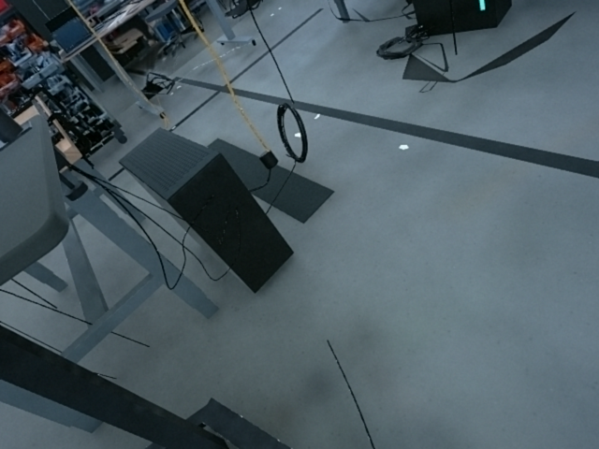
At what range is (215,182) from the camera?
1.24 meters

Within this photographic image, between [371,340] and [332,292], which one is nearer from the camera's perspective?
[371,340]

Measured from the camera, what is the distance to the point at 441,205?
1421mm

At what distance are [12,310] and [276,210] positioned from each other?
5.983ft

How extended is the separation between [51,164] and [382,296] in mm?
1041

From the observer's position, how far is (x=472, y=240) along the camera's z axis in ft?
4.15

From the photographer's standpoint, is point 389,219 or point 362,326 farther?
point 389,219

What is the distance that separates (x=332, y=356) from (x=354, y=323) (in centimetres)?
12.8

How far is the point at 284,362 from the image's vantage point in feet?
4.18

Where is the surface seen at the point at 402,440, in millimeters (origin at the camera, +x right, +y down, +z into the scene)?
(262, 546, 975)

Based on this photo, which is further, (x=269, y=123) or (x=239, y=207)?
(x=269, y=123)

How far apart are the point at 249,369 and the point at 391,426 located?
0.52 metres

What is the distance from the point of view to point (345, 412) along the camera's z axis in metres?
1.08

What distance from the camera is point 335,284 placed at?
1394 millimetres

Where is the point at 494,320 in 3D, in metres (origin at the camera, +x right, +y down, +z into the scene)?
(0.542, 0.266, 1.068)

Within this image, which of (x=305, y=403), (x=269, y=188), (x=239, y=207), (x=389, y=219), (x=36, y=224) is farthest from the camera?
(x=269, y=188)

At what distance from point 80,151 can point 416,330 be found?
4.003 feet

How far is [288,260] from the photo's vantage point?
158.2 centimetres

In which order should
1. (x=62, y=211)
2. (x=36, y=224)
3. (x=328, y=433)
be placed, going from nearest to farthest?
(x=36, y=224) < (x=62, y=211) < (x=328, y=433)

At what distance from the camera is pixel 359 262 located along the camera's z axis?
1.41 meters

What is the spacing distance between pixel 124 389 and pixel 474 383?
848 mm

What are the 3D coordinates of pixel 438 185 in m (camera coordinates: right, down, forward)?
(0.538, -0.150, 1.491)

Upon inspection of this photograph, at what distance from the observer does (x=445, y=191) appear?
145.7 cm
